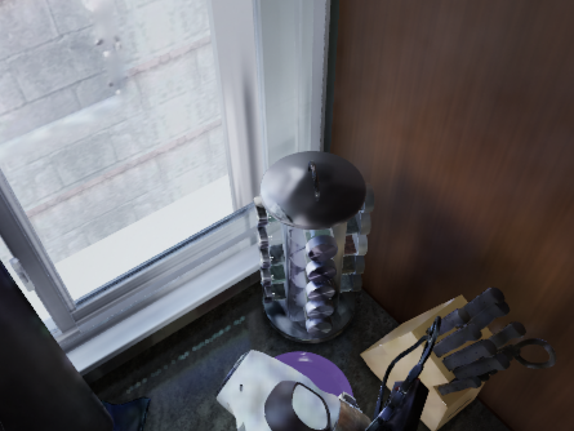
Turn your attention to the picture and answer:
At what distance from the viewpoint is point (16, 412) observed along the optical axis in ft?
2.467

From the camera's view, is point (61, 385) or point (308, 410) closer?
point (308, 410)

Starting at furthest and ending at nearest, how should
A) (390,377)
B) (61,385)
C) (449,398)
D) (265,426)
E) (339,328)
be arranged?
(339,328)
(390,377)
(449,398)
(61,385)
(265,426)

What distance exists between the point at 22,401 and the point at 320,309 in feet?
1.576

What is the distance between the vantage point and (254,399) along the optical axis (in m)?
0.608

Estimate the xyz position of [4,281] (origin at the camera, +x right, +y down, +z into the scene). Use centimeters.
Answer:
(-33.0, 7.8, 65.8)

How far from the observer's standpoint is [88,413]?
82.6 centimetres

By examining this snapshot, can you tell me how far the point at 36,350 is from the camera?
72.8 cm

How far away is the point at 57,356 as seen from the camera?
2.481 feet

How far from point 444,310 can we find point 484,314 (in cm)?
9.1

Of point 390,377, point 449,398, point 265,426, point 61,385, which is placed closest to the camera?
point 265,426

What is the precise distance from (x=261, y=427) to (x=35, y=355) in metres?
0.343

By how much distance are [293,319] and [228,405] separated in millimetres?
445

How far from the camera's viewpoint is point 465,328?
0.754 metres

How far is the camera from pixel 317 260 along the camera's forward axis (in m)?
0.872

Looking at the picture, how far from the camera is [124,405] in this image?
0.985 m

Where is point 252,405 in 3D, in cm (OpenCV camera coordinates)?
(-3.7, 20.2, 60.2)

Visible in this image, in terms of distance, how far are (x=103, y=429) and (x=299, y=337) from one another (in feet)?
1.260

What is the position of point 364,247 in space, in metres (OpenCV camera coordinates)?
(0.132, 0.055, 0.995)

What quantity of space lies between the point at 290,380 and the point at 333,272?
0.882 feet

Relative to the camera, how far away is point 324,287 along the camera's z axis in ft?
3.049

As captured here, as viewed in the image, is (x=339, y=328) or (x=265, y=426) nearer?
(x=265, y=426)
